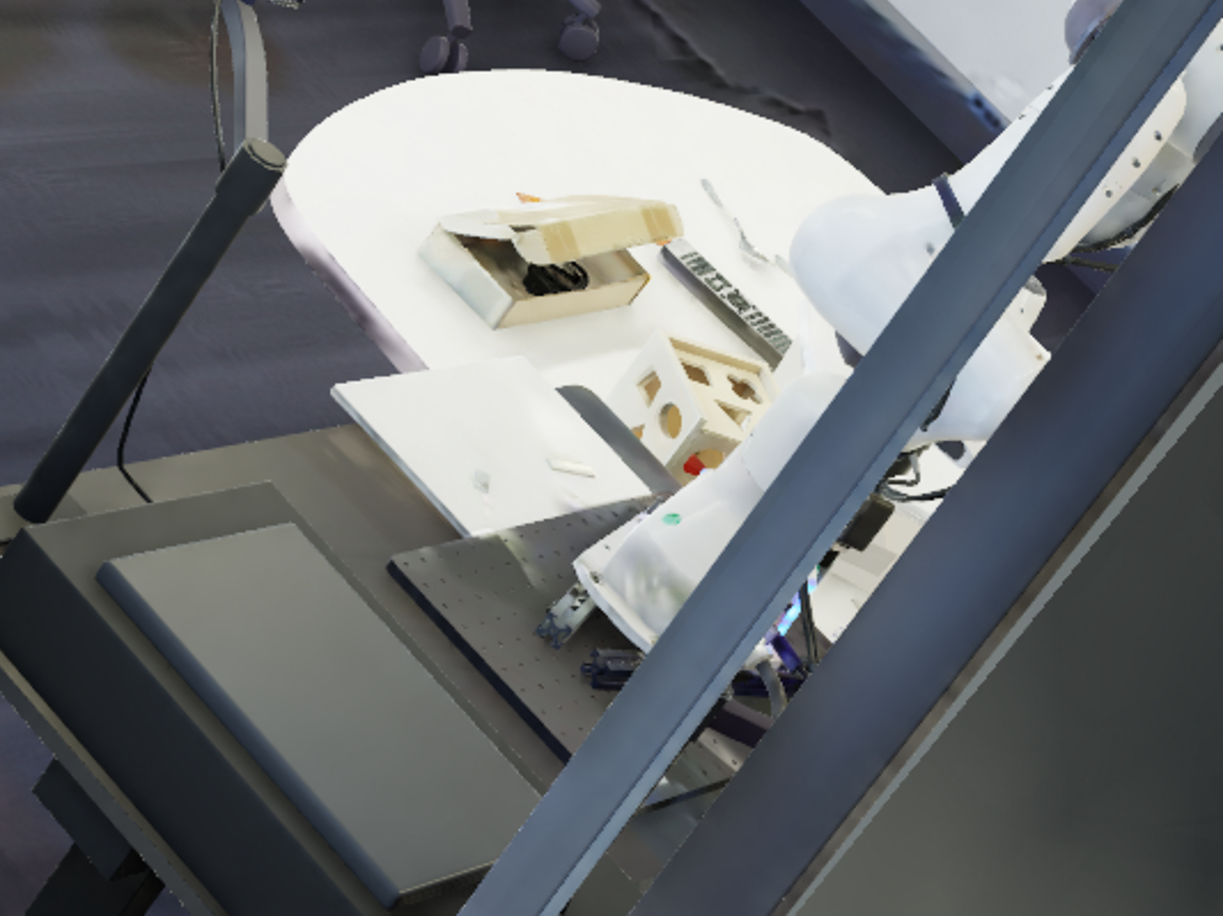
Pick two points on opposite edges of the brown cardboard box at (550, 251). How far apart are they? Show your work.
True span ≈ 12.9 cm
Opposite edges: (544, 200), (560, 318)
Span in pixels = sqrt((560 - 544)^2 + (318 - 200)^2) = 119 px
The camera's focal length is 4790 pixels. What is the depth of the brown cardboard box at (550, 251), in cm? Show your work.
Depth = focal length * true span / span in pixels = 4790 * 12.9 / 119 = 519.3 cm
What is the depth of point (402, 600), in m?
4.003
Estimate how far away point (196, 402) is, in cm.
593.6
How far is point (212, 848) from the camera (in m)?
3.518
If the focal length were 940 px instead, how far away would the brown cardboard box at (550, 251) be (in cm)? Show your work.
Depth = focal length * true span / span in pixels = 940 * 12.9 / 119 = 101.9 cm
